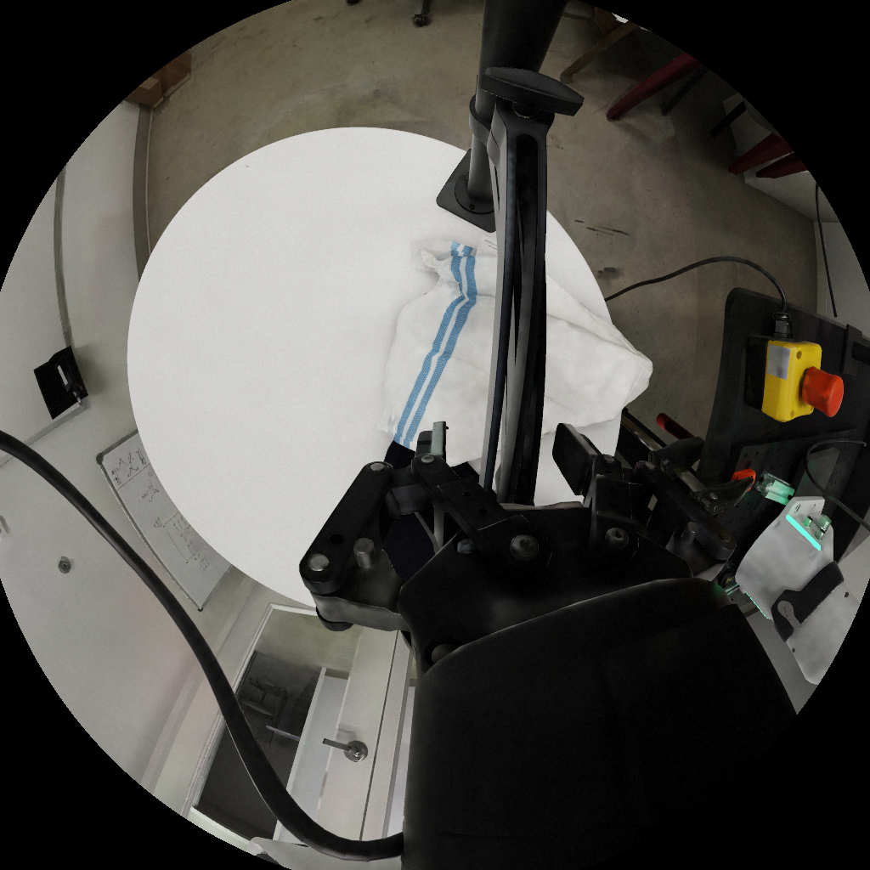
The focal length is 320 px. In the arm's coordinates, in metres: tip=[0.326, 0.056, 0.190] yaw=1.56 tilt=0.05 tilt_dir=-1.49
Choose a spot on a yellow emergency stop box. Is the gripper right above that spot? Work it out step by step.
Yellow emergency stop box: pixel (781, 394)
Spot straight below the gripper: (479, 362)
Error right in the picture ≈ 0.284 m
Error up in the picture ≈ 0.038 m (as if seen from straight overhead; perspective puts the point's pixel below the landing spot)
Picture right, in the arm's axes = (cos(yaw), sin(yaw)) = (cos(1.56), sin(1.56)) = (0.011, 1.000)
Picture up, in the arm's axes = (-sin(yaw), cos(yaw)) = (-1.000, 0.011)
Move = error right × picture right + error up × picture up = 0.284 × (0.011, 1.000) + 0.038 × (-1.000, 0.011) = (-0.035, 0.284) m
Target = tip + move = (0.326, 0.056) + (-0.035, 0.284) = (0.291, 0.340) m
Length of the move = √((-0.035)² + 0.284²) = 0.286 m
Lined up (within 0.02 m)? 0.286 ≥ 0.02, so no
